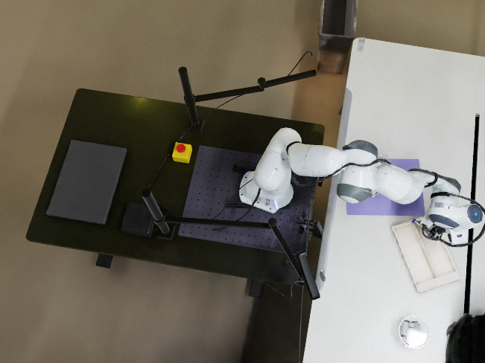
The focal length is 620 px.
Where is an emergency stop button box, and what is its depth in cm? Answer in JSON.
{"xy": [179, 152], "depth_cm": 263.4}
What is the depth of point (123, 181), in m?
2.659
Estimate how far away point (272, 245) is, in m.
2.524
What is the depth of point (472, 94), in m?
2.861
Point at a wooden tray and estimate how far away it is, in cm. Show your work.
Pixel: (428, 273)
Edges: (412, 221), (439, 287)
Size in the image = √((439 − 412)² + (287 − 221)²) = 71 px
Real size ≈ 28.2 cm
Depth = focal length × real size / size in the image = 620 × 28.2 / 71 = 246.3 cm
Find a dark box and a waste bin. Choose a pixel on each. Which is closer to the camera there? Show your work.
Dark box: pixel (135, 220), depth ≈ 253.3 cm
Waste bin: pixel (346, 1), depth ≈ 393.8 cm
Depths: 253.3 < 393.8
Answer: dark box
